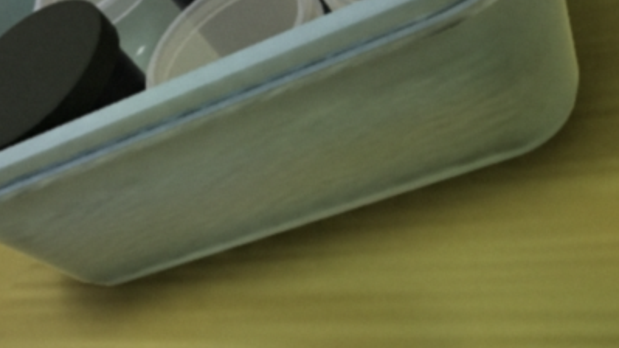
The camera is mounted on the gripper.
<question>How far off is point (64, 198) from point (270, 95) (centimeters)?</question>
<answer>7.9cm</answer>
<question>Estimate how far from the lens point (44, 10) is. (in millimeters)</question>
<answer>312mm</answer>
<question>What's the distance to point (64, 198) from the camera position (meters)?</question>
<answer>0.278m</answer>
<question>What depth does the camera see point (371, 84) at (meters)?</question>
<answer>0.241m</answer>
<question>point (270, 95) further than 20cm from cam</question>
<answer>Yep</answer>
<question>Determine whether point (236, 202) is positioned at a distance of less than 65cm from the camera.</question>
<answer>Yep</answer>
